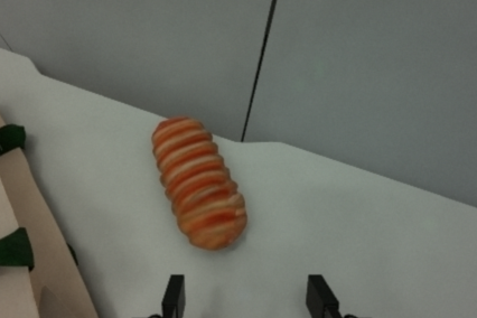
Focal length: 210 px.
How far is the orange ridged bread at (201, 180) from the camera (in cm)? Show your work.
Physical size ≈ 6.4 cm
Edges: (165, 195), (229, 170)
Size in pixels = √((229 - 165)² + (195 - 170)²) = 69 px
Distance = focal length × physical size / size in pixels = 210 × 6.4 / 69 = 19.5 cm
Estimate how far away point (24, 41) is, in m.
0.31
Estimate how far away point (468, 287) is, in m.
0.18
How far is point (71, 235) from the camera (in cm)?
18.4
